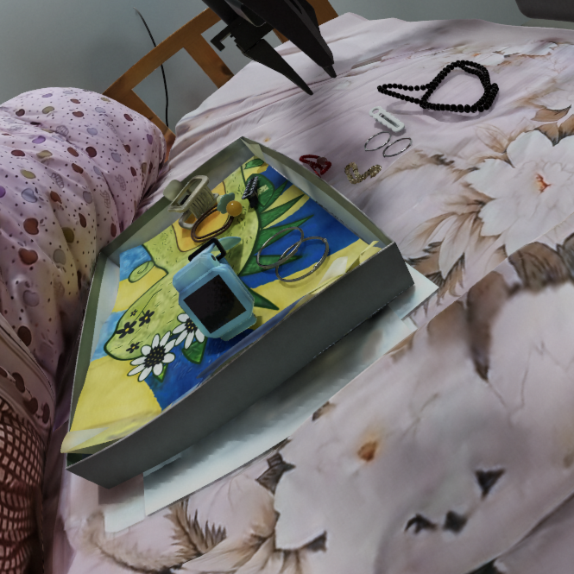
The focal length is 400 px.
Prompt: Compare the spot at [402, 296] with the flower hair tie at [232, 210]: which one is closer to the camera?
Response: The spot at [402, 296], by the look of it.

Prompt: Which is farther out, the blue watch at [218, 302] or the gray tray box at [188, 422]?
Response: The blue watch is more distant.

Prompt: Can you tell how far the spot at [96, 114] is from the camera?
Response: Its depth is about 0.579 meters.

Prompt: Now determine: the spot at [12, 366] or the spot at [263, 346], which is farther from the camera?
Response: The spot at [12, 366] is the farther one.

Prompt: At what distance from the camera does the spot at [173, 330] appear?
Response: 0.333 meters.

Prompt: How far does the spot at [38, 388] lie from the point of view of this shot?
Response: Estimated at 0.296 meters.

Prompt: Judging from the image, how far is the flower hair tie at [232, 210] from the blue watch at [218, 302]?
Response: They're about 0.160 meters apart.

